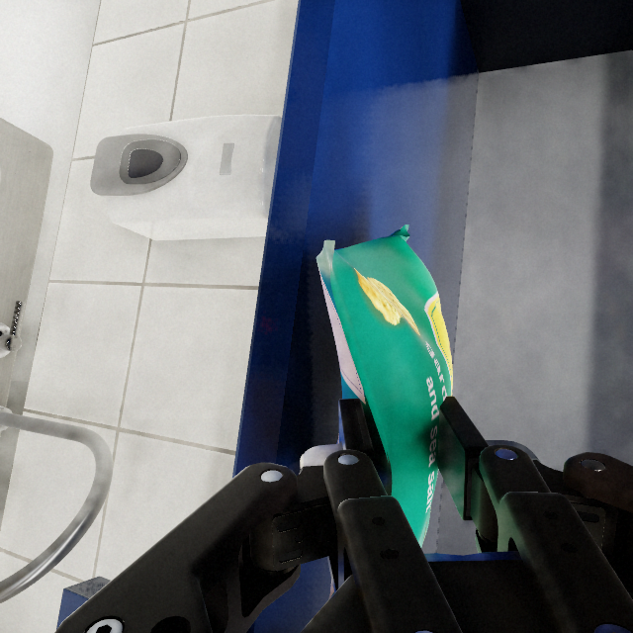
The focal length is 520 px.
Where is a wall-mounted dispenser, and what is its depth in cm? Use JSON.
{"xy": [155, 156], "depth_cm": 60.6}
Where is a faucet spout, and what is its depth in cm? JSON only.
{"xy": [62, 543], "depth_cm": 48.5}
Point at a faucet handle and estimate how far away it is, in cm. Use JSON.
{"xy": [12, 337], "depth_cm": 69.9}
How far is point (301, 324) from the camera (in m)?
0.218
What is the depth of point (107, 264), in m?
0.766
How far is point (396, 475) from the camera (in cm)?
14.9
